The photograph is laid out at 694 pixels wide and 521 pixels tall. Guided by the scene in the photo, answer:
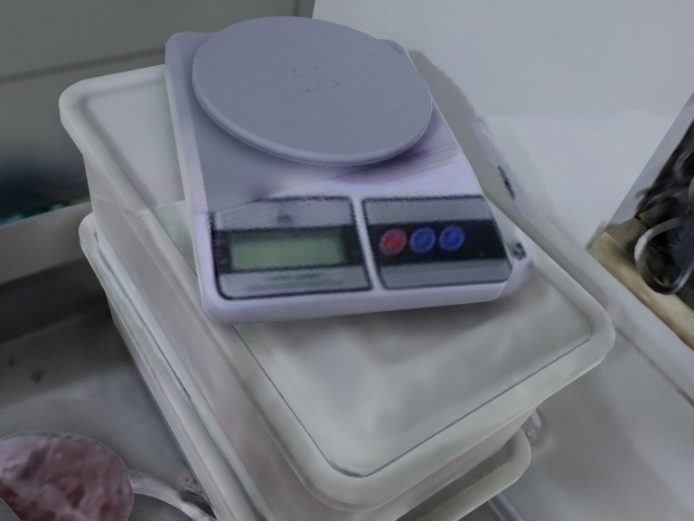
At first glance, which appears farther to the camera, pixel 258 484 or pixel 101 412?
pixel 101 412

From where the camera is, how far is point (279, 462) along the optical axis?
0.331m

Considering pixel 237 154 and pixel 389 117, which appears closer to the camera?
pixel 237 154

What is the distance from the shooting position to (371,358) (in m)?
0.328

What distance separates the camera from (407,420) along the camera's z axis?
0.309 metres

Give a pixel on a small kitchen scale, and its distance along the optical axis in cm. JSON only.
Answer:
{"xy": [391, 223], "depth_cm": 34.6}

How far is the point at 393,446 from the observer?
29.9 cm

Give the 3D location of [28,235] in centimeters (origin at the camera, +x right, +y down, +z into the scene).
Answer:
(-23.8, -1.9, 52.4)

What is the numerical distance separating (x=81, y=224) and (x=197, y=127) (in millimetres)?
192

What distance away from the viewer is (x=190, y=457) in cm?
49.6

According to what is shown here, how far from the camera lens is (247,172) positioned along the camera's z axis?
0.345m

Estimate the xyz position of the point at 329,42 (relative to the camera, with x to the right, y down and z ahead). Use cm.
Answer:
(-1.1, -13.2, 42.5)

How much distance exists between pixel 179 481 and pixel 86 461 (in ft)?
0.266

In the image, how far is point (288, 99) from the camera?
14.84 inches

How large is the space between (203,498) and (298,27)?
33.5 cm

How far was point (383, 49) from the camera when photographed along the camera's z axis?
1.413 ft

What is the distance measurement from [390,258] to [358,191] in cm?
4.2

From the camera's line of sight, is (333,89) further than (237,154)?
Yes
